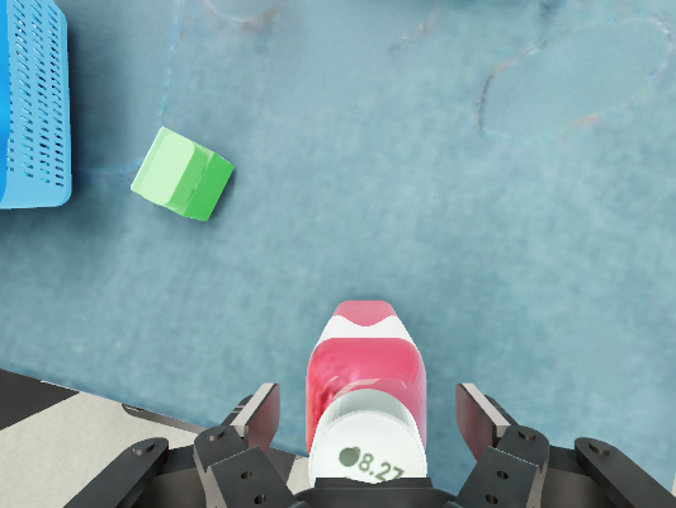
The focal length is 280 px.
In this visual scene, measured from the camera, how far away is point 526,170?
0.851 feet

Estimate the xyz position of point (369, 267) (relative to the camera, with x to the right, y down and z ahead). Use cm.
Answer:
(3.4, 1.3, 27.4)

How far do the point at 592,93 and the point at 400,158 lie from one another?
8.04 inches

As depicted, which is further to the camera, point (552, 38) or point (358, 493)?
point (552, 38)

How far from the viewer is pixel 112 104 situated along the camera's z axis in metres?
0.301

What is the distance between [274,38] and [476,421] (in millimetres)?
357

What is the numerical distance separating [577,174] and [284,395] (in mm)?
366

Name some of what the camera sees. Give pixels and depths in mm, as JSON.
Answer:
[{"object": "green block", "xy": [176, 186], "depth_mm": 233}]

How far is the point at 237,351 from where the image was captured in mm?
286

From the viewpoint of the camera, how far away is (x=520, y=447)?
79 mm

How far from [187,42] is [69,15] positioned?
12.4cm

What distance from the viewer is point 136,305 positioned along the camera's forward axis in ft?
0.972

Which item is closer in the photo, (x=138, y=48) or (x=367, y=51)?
(x=367, y=51)

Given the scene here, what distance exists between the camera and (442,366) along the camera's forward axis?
0.871ft

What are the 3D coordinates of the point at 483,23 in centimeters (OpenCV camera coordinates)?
(14.9, -23.3, 26.5)

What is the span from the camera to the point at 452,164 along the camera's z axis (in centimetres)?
26.7

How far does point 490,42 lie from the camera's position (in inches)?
10.40
